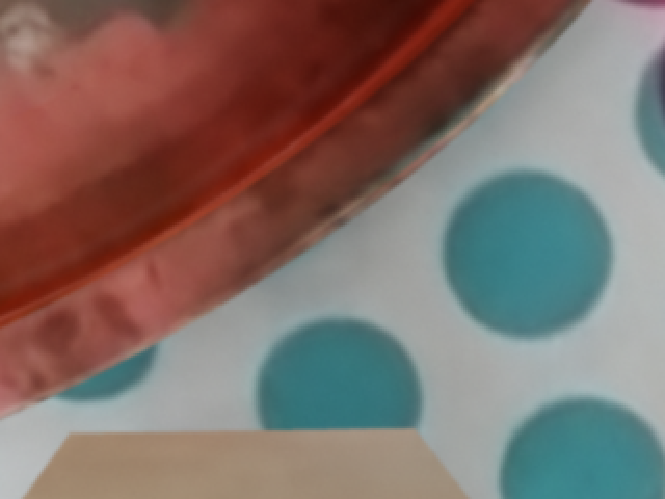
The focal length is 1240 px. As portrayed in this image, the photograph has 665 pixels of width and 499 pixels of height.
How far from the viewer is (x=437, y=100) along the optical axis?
0.149m

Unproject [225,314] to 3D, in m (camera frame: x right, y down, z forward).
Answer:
(-0.016, 0.010, 0.188)

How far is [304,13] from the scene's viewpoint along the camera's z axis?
185mm

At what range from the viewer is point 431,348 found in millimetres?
189

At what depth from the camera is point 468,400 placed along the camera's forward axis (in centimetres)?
19.0

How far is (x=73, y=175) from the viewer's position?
184 millimetres

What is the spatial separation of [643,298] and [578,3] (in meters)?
0.056

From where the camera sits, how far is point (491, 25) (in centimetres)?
15.0

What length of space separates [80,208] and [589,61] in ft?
0.257

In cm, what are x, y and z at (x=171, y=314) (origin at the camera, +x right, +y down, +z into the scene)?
(-1.9, 0.8, 14.8)

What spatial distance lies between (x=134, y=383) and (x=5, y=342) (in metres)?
0.042

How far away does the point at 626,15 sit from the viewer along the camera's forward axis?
0.618ft

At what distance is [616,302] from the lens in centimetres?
18.9

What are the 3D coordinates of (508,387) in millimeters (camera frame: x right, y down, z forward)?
(27, 21, 190)

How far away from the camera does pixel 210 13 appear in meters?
0.184

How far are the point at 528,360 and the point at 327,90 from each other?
5.1cm

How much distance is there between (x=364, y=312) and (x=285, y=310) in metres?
0.012

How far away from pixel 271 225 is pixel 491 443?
0.062 m
